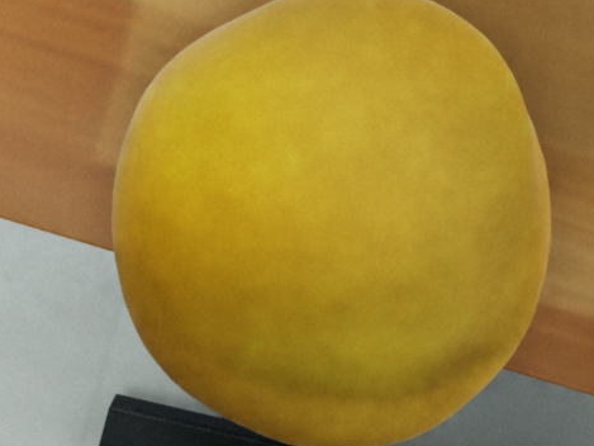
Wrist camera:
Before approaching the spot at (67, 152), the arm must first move 53mm left and 18mm up.
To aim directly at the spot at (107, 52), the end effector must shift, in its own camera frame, up.
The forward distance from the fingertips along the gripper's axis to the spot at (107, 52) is 58mm.
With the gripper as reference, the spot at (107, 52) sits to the left.
